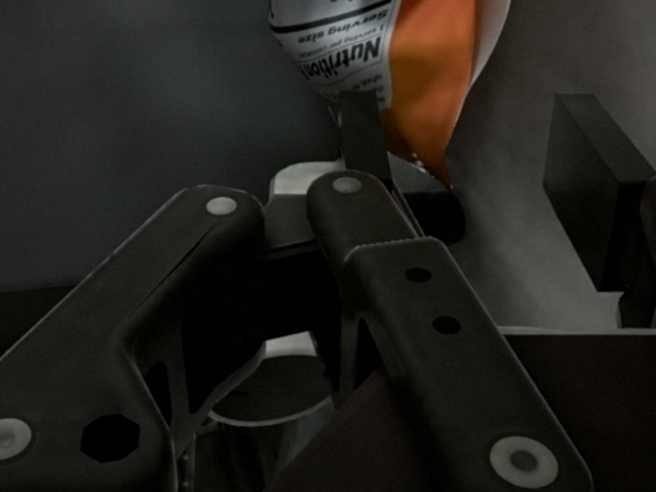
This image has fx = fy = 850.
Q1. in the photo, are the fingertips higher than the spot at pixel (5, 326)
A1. yes

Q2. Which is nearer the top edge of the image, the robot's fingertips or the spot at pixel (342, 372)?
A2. the robot's fingertips

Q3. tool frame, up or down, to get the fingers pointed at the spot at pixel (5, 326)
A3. down

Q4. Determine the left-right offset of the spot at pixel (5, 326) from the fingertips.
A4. left by 106 mm

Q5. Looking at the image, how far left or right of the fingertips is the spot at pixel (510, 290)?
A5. right by 28 mm

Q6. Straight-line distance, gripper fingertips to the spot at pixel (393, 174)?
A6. approx. 136 mm

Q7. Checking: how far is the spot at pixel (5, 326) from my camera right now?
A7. approx. 216 mm

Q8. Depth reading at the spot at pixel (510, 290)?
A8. approx. 240 mm

